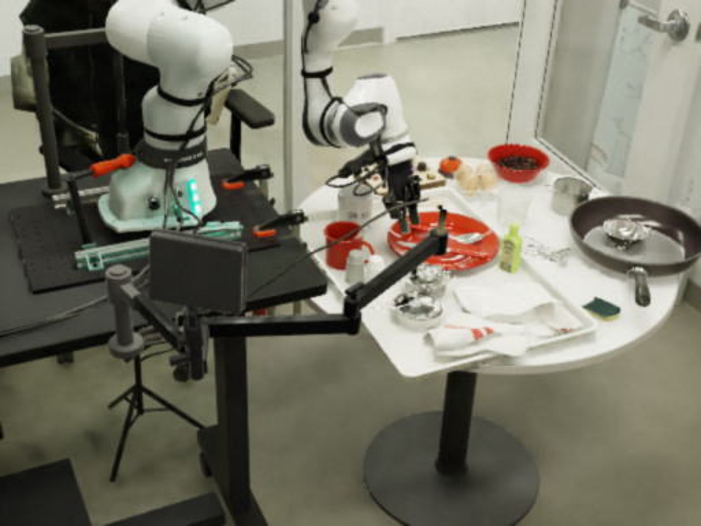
**Estimate, in the real 3D scene, the distance from the grey shaker @ (353, 274) to the office chair @ (247, 107). Measure in feet.**
3.6

**Give me the depth of the green bottle @ (512, 245). Measure in feet.**
7.0

**Nearer to camera: the grey shaker @ (353, 274), or the office chair @ (247, 107)?**
grey shaker

**Where along the depth axis is the white cloth @ (556, 319), counting from the camera? Measure in feet.**
6.6

